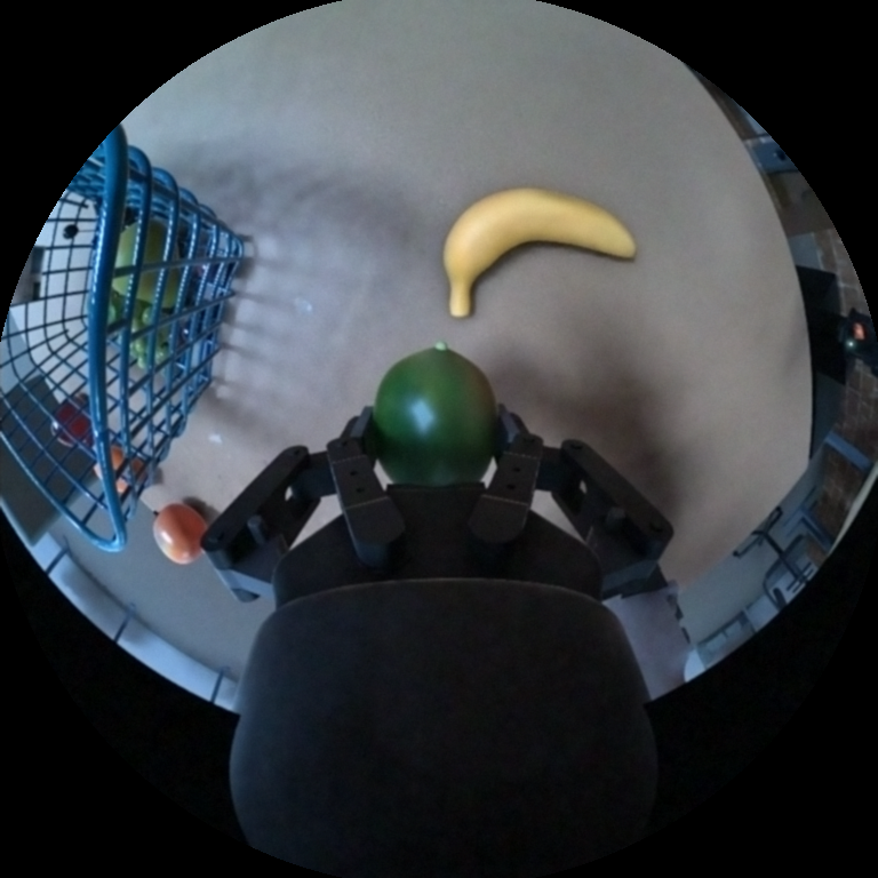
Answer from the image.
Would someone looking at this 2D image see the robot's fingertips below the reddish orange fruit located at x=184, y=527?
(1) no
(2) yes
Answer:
(1)
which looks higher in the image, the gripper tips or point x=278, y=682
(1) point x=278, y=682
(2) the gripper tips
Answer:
(2)
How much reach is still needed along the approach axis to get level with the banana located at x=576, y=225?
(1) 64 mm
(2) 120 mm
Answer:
(1)
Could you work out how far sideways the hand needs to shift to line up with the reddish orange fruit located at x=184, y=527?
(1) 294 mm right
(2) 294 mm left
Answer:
(2)
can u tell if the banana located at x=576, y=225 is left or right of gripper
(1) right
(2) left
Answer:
(1)
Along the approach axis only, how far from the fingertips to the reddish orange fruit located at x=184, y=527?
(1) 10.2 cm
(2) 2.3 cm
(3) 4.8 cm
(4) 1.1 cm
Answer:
(3)
